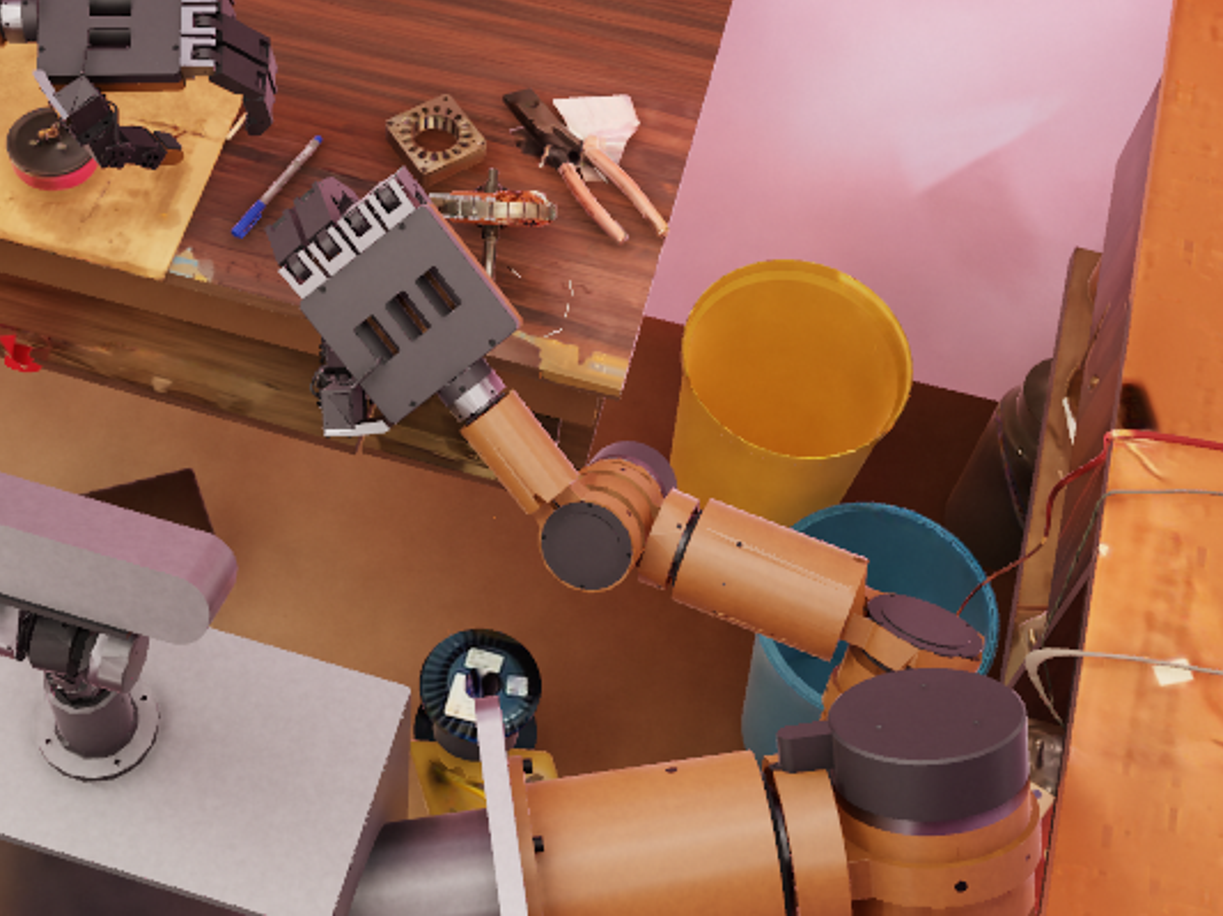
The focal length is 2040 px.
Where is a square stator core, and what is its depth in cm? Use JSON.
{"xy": [427, 173], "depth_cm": 197.0}
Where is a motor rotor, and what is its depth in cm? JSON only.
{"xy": [512, 210], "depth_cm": 184.6}
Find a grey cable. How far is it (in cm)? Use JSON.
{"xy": [1031, 662], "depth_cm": 177.3}
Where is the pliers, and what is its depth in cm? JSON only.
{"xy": [554, 141], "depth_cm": 201.1}
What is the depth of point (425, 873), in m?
1.234
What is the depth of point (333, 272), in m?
1.534
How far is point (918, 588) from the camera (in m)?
2.486
